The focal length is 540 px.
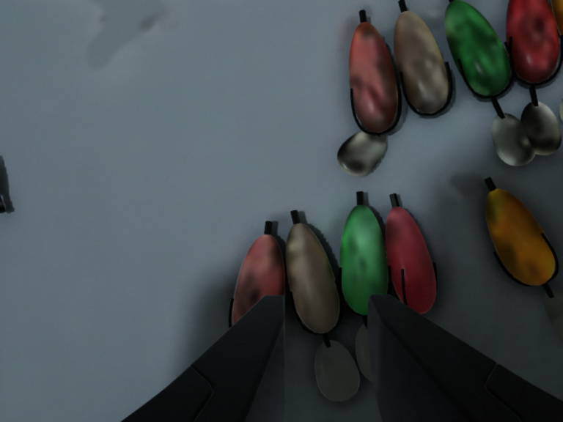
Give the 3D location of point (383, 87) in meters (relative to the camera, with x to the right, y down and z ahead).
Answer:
(0.031, -0.038, 0.163)

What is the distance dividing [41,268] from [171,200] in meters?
0.05

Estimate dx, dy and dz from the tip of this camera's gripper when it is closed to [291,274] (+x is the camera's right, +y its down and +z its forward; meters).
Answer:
(-0.006, -0.004, 0.048)

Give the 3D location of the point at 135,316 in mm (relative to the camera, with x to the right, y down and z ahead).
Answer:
(-45, 32, 165)

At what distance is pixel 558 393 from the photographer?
0.521ft

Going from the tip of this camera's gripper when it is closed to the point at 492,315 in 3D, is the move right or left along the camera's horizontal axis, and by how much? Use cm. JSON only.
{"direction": "right", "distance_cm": 5.5}

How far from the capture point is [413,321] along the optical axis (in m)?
0.09

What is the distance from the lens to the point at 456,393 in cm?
6.6

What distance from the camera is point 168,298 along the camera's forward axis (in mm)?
166

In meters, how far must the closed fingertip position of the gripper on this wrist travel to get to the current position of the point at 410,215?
0.07

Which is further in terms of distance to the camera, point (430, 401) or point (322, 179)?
point (322, 179)

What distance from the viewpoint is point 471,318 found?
16.3 cm

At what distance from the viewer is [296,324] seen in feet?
0.54

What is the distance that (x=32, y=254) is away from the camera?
16.9 cm

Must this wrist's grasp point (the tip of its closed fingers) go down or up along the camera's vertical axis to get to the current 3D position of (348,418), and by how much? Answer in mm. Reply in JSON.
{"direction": "down", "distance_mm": 40}

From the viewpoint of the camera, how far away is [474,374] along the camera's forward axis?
7.1 centimetres

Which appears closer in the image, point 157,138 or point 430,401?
point 430,401

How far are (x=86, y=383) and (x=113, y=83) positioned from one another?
0.10 meters

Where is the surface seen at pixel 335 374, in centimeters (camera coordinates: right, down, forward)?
(1.6, 4.8, 15.8)

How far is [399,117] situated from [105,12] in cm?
10.4

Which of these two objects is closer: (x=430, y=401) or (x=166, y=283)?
(x=430, y=401)

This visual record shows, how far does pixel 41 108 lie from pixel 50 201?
3.1cm

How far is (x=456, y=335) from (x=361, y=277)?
3.6 centimetres

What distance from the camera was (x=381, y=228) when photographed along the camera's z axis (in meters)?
0.17
